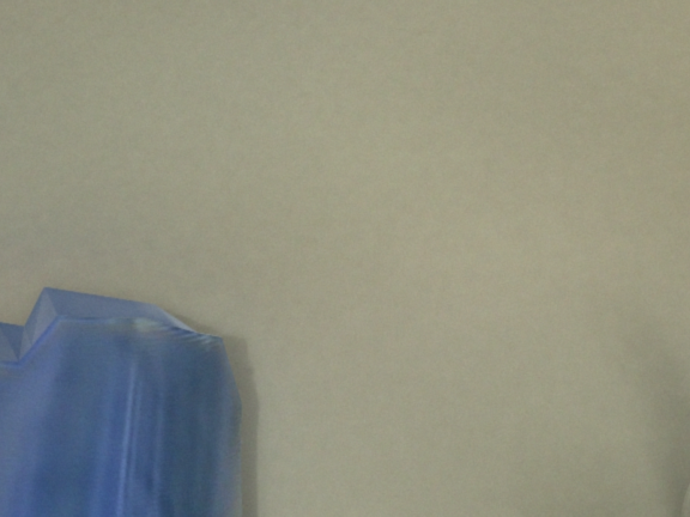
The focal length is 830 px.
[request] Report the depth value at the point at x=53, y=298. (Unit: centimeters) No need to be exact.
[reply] 42 cm.
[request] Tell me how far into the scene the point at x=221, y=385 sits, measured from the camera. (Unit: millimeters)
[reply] 386 mm.
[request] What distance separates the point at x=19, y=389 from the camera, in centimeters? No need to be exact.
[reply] 38 cm.
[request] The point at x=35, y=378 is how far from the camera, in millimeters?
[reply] 379 mm.
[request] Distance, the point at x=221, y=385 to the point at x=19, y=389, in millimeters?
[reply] 88 mm.
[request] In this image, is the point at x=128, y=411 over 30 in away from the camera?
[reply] No.
